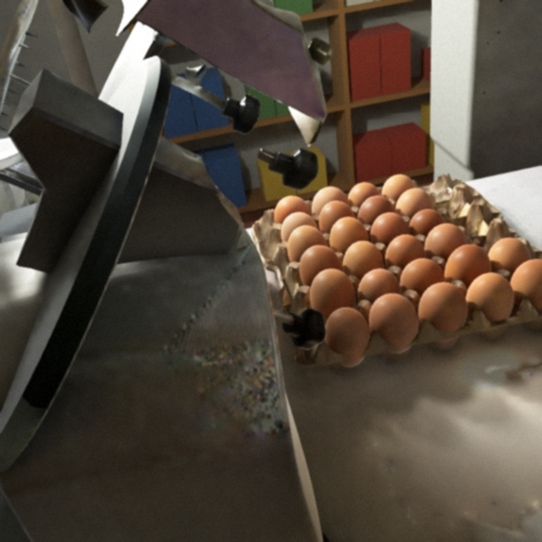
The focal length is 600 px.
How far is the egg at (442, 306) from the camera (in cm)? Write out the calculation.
Physical size ~ 4.3 cm
Edge pixels: (420, 298), (466, 315)
Apparent size = sqrt((466 - 420)**2 + (315 - 298)**2) = 49 px
Depth = focal length * physical size / apparent size = 600 * 4.3 / 49 = 52.7 cm
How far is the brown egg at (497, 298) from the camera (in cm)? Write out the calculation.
Physical size ~ 4.1 cm
Edge pixels: (469, 288), (513, 304)
Apparent size = sqrt((513 - 469)**2 + (304 - 288)**2) = 47 px
Depth = focal length * physical size / apparent size = 600 * 4.1 / 47 = 52.3 cm
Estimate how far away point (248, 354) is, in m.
0.334
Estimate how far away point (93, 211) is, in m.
0.299
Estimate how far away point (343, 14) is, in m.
2.323
